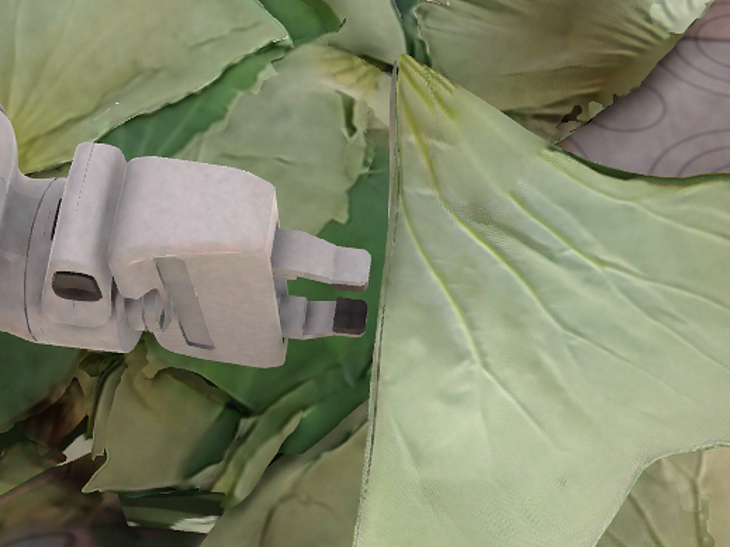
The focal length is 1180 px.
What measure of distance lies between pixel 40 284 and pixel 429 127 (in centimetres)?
23.2

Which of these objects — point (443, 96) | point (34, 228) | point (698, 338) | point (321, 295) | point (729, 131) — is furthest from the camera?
point (729, 131)

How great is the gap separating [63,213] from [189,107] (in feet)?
1.738

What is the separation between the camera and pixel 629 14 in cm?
149.9

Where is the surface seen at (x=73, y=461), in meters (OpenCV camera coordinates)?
(-0.261, 0.169, 1.066)

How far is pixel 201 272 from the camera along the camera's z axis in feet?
1.850

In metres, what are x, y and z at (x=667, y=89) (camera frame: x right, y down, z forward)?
(0.367, -0.223, 1.416)

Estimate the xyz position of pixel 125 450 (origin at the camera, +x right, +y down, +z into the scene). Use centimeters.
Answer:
(-19.4, 14.4, 96.1)

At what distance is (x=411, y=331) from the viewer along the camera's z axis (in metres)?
0.629

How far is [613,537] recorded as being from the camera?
82.1 centimetres

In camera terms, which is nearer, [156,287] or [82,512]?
[156,287]

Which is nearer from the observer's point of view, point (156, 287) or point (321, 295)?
point (156, 287)

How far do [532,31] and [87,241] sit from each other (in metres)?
1.041

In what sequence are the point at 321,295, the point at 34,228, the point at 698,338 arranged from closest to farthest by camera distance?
1. the point at 34,228
2. the point at 698,338
3. the point at 321,295

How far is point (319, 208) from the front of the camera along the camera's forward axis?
101.9 cm

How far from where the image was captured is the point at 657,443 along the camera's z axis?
1.936ft

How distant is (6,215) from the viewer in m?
0.581

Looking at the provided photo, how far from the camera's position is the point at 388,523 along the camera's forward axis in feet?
1.937

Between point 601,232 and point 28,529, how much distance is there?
0.608 m

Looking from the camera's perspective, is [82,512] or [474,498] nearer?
[474,498]

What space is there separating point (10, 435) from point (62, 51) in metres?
0.342

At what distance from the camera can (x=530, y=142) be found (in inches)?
26.26

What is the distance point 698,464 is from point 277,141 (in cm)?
46.2
